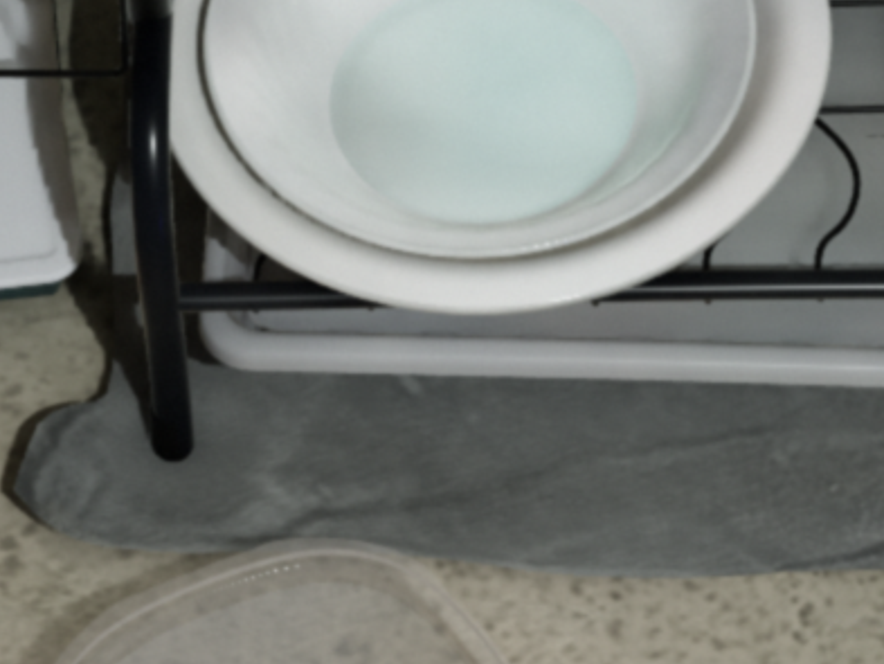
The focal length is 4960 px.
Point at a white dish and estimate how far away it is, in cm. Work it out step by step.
Pixel: (372, 79)
Opposite edges: (203, 59), (752, 59)
Apparent span = 752 - 203 = 549 px
Real span ≈ 18.3 cm
Distance from the camera = focal length × real span / apparent span = 4960 × 18.3 / 549 = 165.3 cm
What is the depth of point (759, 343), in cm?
165.3
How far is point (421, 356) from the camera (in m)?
1.65
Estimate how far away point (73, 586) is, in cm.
167.2
